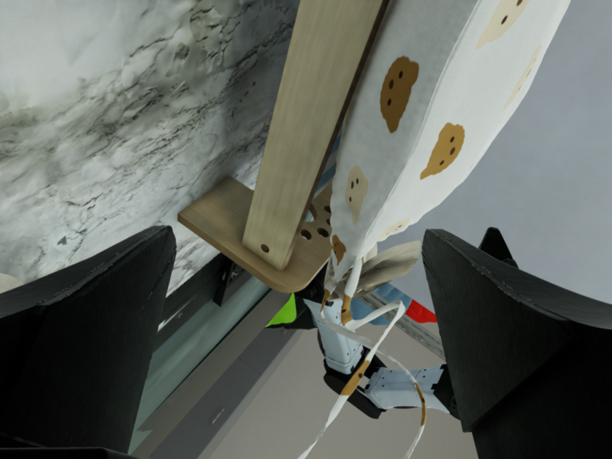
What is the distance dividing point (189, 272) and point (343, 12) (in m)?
0.403

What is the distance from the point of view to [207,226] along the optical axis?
445mm

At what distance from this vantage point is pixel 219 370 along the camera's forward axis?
113.8 centimetres

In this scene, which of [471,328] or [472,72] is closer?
[471,328]

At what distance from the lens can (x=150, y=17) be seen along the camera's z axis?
0.271 m

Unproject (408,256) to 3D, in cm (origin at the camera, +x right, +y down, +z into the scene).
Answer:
(7.8, 2.1, 32.8)

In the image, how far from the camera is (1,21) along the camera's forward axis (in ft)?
0.651

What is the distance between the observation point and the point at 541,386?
0.083m

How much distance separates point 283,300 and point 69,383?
127.7 cm

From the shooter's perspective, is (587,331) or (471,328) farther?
(471,328)

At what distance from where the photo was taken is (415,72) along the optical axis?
21.7cm

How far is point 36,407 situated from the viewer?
0.080 m

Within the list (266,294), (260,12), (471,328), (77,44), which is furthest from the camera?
(266,294)

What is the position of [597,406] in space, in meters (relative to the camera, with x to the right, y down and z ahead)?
(0.045, 0.027, 0.067)

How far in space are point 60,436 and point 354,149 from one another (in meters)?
0.232

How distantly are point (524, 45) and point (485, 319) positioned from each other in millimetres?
196

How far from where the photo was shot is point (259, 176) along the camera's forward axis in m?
0.373
